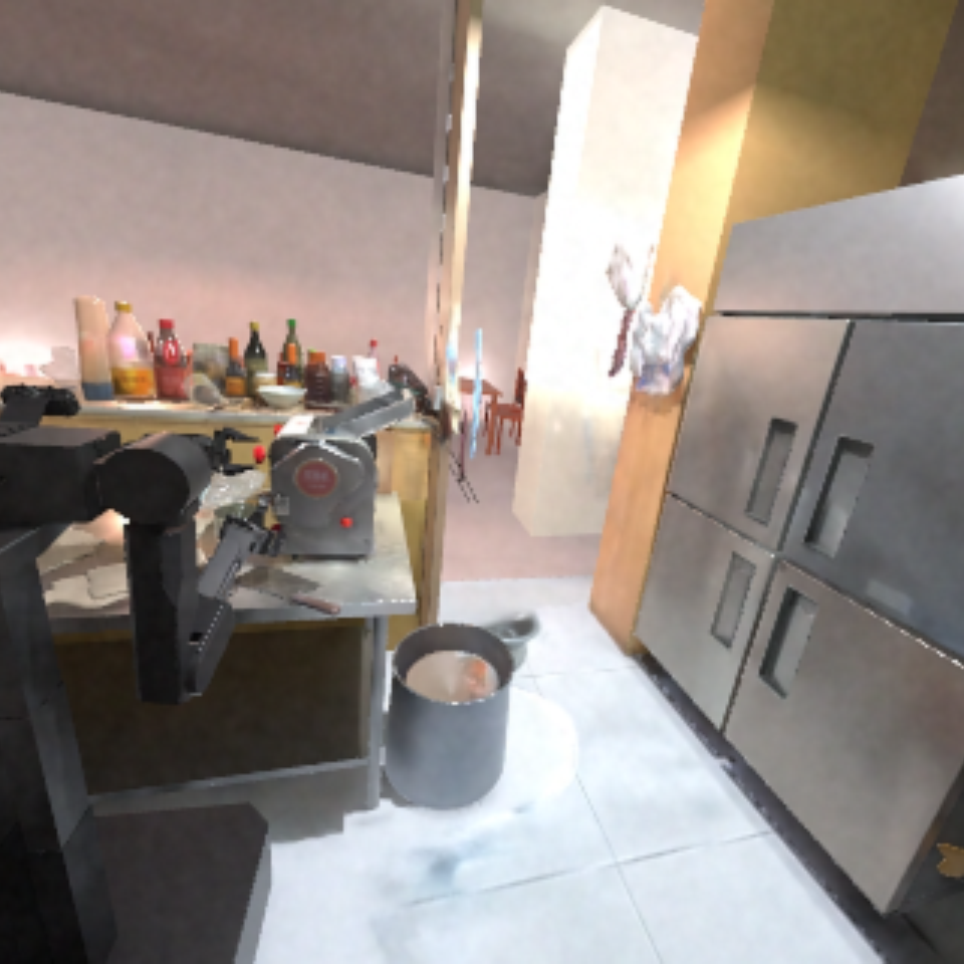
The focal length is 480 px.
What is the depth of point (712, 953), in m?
1.247
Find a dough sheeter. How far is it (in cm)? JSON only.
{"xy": [326, 513], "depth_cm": 129.9}
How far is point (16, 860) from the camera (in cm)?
80.3
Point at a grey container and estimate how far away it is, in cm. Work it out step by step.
Position in the image: (435, 733)
Edge pixels: (389, 710), (508, 722)
Size in pixels = sqrt((508 - 389)^2 + (722 - 710)^2) = 120 px
Real size ≈ 38.3 cm
Distance = focal length * real size / size in pixels = 480 * 38.3 / 120 = 153.2 cm
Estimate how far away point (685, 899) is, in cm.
136.2
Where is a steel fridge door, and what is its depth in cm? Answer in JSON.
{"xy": [697, 561], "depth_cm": 190.3}
